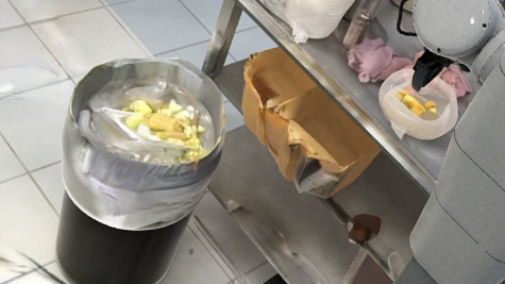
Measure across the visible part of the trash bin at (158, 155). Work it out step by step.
Real span ~ 33.2 cm
Edges: (61, 174), (209, 182)
Apparent span = sqrt((209 - 61)**2 + (182 - 174)**2) = 148 px
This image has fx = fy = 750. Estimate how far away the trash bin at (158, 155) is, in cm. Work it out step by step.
Distance from the camera = focal length * real span / apparent span = 750 * 33.2 / 148 = 168.2 cm
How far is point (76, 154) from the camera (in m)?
1.636
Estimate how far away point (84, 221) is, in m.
1.778
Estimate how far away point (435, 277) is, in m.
1.165
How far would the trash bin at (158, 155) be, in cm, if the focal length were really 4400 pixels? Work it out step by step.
Distance from the camera = focal length * real span / apparent span = 4400 * 33.2 / 148 = 987.0 cm
